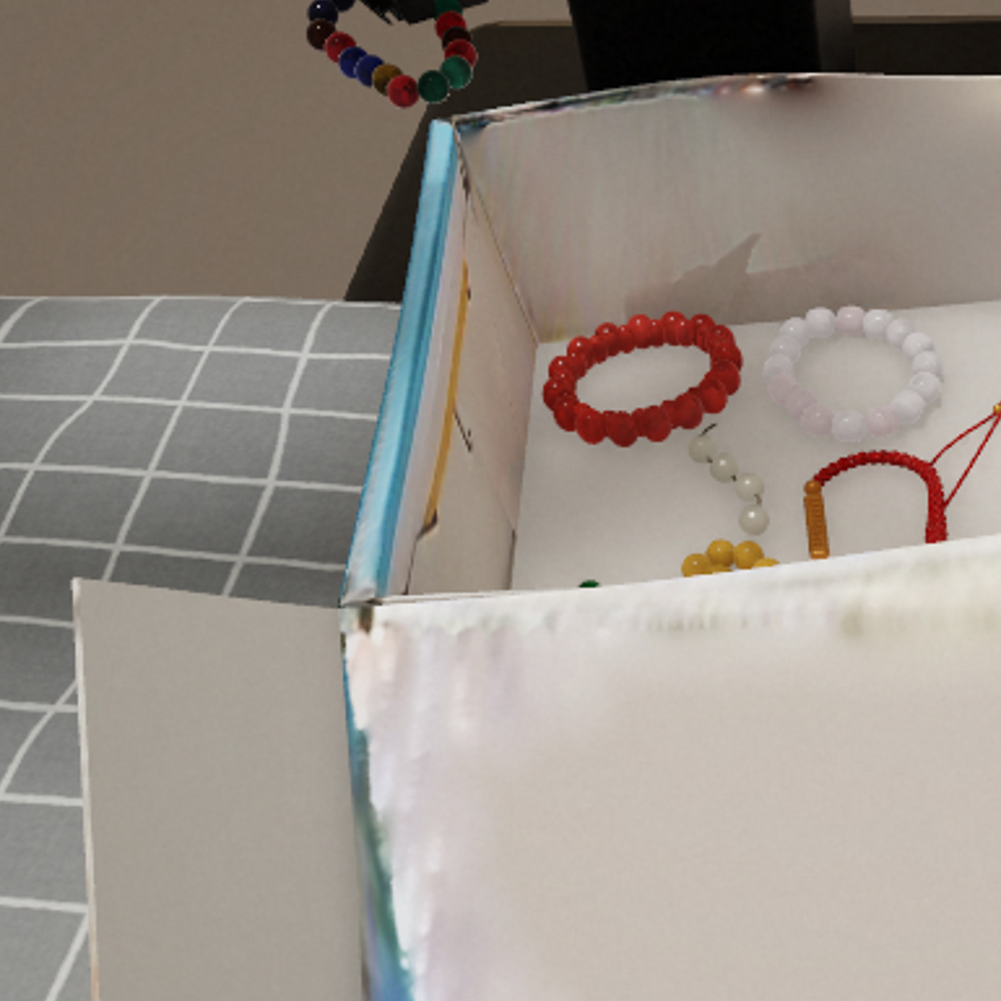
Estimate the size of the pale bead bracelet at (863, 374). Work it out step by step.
Physical size ≈ 7.0 cm
Edge pixels: (764, 374), (943, 374)
Size in pixels = 943 - 764 = 179 px
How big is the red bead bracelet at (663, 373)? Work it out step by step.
Physical size ≈ 8.0 cm
Edge pixels: (546, 403), (740, 355)
Size in pixels = √((740 - 546)² + (403 - 355)²) = 200 px
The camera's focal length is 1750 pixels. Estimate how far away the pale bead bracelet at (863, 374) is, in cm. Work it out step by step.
Distance from the camera = focal length × physical size / size in pixels = 1750 × 7.0 / 179 = 68.4 cm
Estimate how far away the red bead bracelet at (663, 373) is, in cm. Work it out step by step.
Distance from the camera = focal length × physical size / size in pixels = 1750 × 8.0 / 200 = 70.0 cm
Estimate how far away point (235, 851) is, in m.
0.41
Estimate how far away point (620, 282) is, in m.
0.71
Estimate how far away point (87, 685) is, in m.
0.36
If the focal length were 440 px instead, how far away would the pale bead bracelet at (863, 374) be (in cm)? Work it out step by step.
Distance from the camera = focal length × physical size / size in pixels = 440 × 7.0 / 179 = 17.2 cm
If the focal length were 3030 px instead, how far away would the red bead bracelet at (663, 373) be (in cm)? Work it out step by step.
Distance from the camera = focal length × physical size / size in pixels = 3030 × 8.0 / 200 = 121.2 cm
